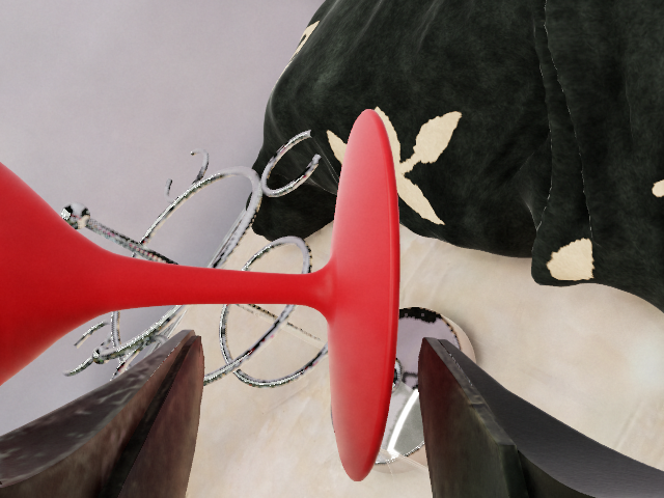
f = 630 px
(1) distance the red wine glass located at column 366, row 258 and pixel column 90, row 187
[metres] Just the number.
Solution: 0.821
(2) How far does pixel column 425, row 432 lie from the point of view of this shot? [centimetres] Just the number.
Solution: 14.2
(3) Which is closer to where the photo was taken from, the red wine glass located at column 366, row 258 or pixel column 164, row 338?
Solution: red wine glass located at column 366, row 258
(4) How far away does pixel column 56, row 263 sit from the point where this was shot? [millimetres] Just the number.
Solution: 123
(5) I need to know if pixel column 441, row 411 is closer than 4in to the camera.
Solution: no
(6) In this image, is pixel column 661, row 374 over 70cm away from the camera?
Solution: no
